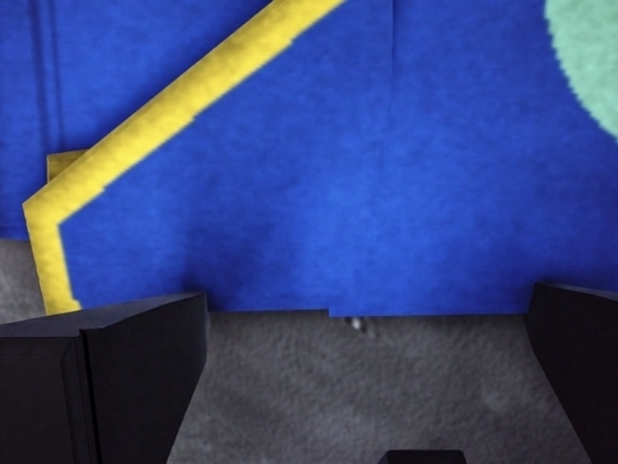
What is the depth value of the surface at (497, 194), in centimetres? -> About 15.1 cm from the camera.
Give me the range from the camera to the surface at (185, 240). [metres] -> Close to 0.155 m.
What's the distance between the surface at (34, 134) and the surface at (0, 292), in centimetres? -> Roughly 4.7 cm in a straight line.
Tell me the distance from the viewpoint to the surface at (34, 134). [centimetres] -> Its depth is about 15.4 cm.
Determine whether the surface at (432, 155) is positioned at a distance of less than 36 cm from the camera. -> yes
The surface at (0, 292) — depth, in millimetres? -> 178 mm from the camera.
